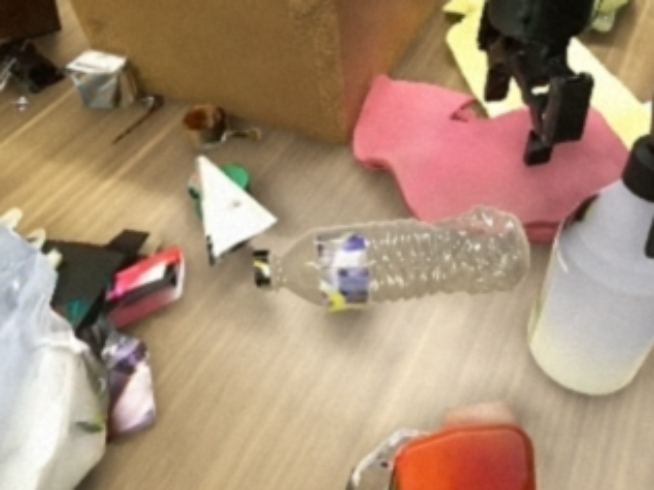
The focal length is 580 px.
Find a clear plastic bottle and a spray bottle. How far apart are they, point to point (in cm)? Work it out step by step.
Clear plastic bottle: at (398, 245), depth ~ 44.6 cm
Spray bottle: at (650, 267), depth ~ 31.9 cm
Difference across the image ~ 11.8 cm
Depth difference = 44.6 - 31.9 = 12.7 cm
Total distance = sqrt(difference across the image**2 + depth difference**2) = sqrt(11.8**2 + 12.7**2) = 17.3 cm
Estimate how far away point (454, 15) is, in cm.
80.2
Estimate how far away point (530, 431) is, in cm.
40.1
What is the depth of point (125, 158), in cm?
65.4
